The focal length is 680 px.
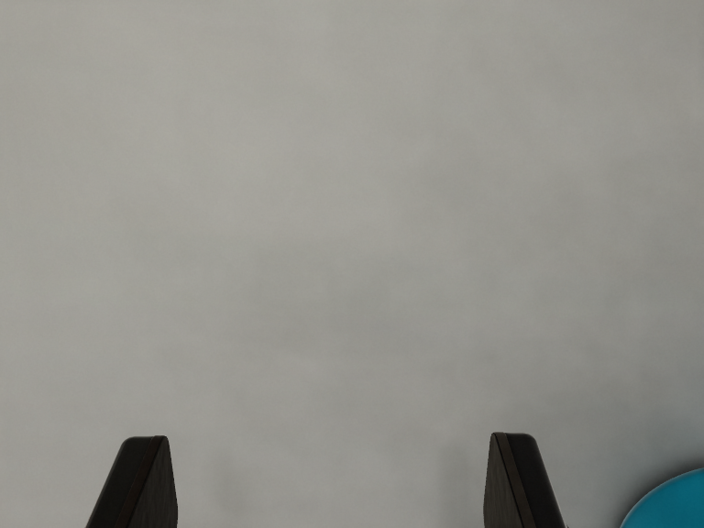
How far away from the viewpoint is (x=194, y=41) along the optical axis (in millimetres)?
151

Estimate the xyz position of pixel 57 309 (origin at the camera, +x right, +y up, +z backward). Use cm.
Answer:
(-7.8, -1.2, -17.9)

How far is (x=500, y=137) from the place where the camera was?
157mm

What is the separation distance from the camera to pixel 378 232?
0.168 meters

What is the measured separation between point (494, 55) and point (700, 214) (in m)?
0.064

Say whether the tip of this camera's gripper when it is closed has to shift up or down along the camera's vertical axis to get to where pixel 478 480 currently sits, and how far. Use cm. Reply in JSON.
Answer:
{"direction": "down", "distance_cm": 2.6}

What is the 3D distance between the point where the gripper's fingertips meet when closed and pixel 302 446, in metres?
0.069

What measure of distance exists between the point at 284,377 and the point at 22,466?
0.282 feet

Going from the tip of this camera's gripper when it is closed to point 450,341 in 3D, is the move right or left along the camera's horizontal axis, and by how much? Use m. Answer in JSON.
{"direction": "right", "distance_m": 0.030}

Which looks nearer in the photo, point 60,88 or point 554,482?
point 60,88

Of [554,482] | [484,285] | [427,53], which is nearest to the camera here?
[427,53]

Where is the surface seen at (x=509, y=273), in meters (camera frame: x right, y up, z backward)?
(0.040, -0.002, -0.171)

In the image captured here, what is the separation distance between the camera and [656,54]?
149 mm

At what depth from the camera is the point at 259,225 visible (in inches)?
6.61

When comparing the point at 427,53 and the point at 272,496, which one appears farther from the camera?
the point at 272,496

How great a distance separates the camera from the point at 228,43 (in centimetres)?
15.1

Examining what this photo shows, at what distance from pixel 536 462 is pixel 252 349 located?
3.64 inches

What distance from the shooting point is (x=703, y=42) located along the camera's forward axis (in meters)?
0.147

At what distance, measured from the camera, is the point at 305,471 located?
0.198 metres

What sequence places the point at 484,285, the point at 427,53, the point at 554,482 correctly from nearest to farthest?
the point at 427,53 → the point at 484,285 → the point at 554,482

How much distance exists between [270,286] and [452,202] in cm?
5.1

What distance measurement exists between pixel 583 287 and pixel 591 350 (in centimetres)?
1.9

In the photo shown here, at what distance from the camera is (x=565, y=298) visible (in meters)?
0.173

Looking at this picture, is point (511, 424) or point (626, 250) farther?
point (511, 424)

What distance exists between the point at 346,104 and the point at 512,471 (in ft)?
0.290

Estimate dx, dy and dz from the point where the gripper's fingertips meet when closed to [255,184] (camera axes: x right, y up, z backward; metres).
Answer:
(-0.019, 0.056, -0.036)

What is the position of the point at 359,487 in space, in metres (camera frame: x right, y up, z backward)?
(0.002, -0.066, -0.200)
